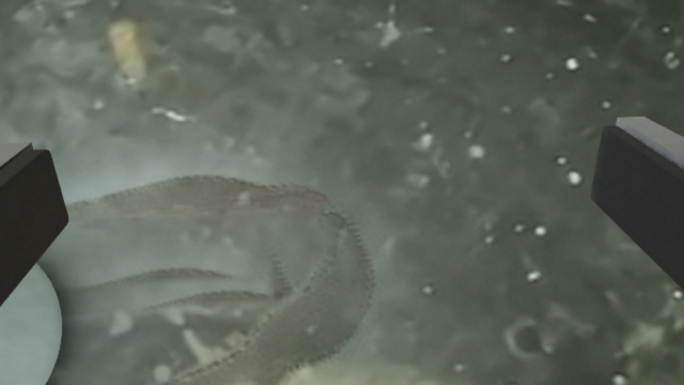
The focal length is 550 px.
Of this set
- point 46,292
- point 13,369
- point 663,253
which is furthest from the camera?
point 46,292

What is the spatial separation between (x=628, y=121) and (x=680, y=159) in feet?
0.05

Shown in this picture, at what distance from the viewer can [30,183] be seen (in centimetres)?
7.4

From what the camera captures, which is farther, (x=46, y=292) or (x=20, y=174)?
(x=46, y=292)

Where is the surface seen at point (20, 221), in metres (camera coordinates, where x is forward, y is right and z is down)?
(0.071, -0.042, 0.004)

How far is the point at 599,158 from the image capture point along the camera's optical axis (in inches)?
3.30

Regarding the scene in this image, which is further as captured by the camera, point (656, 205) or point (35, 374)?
point (35, 374)

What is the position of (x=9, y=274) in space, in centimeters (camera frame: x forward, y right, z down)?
(6.8, -4.1, 1.0)

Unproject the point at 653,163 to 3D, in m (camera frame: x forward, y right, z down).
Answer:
(0.070, 0.040, -0.004)

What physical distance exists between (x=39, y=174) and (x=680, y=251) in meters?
0.08

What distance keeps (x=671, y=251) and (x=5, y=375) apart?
175mm

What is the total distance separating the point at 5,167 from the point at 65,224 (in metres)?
0.01

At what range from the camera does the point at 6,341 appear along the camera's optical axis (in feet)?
0.52

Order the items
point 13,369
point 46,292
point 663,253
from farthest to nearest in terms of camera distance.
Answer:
point 46,292 → point 13,369 → point 663,253

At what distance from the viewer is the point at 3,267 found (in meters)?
0.07

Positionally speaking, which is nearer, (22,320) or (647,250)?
(647,250)

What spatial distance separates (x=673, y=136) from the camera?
0.08 m

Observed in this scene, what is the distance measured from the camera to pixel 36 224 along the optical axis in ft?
0.25

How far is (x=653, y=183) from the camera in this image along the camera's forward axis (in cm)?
7.0

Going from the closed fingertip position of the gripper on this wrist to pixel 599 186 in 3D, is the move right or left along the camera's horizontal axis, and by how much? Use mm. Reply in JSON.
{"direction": "right", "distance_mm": 41}

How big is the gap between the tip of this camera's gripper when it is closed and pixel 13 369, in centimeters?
13.9

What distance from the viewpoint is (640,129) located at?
0.08m

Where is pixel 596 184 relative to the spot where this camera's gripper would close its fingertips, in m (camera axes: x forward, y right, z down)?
(0.001, 0.041, 0.002)

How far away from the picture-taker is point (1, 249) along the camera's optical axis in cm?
6.7

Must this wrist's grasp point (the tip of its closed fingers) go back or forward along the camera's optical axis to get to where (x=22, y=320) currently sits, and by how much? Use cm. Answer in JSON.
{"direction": "forward", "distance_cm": 8.7}
